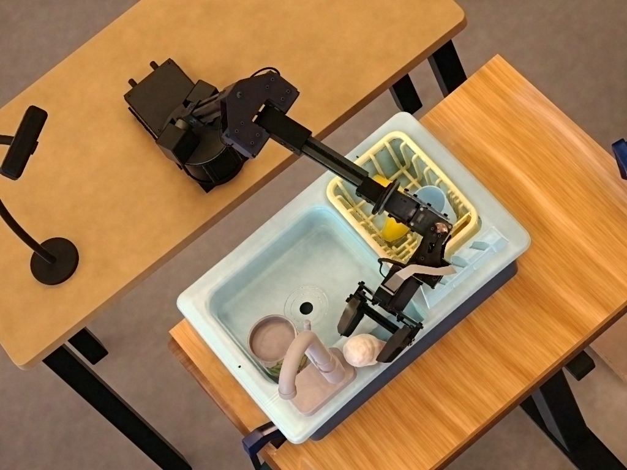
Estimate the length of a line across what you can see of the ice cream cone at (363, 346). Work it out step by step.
Real size ~ 4.5 cm
Edges: (354, 366), (369, 334)
Size in pixels = sqrt((369 - 354)**2 + (366 - 334)**2) = 35 px
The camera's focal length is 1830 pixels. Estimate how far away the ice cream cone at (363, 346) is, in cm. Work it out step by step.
Distance from the camera = focal length * real size / size in pixels = 1830 * 4.5 / 35 = 235.3 cm
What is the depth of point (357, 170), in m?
2.230
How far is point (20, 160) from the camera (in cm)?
223.9
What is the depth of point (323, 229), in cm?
242.8
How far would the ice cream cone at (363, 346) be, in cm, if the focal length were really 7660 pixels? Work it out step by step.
Distance from the camera = focal length * real size / size in pixels = 7660 * 4.5 / 35 = 984.9 cm
